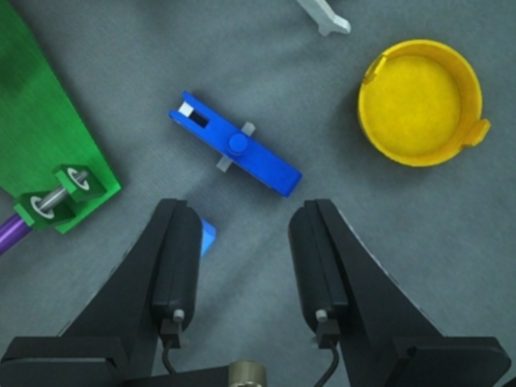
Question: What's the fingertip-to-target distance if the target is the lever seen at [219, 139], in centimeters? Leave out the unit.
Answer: 10.4

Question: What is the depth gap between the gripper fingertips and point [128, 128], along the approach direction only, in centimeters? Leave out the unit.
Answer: 12.1

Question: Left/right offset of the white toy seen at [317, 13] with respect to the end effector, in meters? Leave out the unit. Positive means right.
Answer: 0.050

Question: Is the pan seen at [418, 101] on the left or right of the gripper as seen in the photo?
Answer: right

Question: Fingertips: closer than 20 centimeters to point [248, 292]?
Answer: Yes.

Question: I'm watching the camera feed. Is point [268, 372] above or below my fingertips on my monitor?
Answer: Below.

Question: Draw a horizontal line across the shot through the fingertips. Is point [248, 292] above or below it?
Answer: Below.

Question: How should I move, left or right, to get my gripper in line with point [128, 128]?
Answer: left

